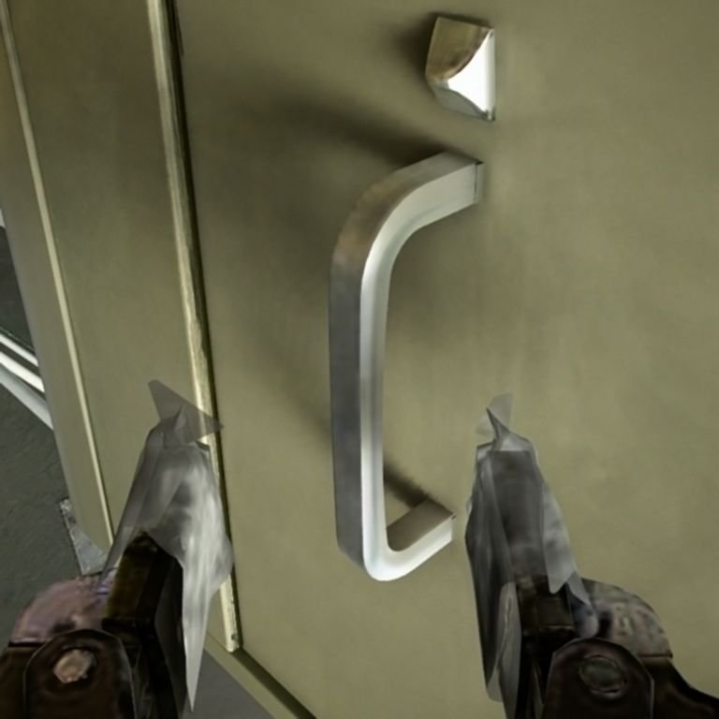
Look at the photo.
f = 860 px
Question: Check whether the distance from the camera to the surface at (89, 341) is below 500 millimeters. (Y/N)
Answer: Y

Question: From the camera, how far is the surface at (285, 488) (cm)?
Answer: 26.0 centimeters.

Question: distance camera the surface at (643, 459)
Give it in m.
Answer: The camera is 0.156 meters from the surface at (643, 459).

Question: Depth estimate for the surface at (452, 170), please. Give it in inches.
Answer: 6.0 inches from the camera.

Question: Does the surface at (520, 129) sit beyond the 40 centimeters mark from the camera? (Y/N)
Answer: N

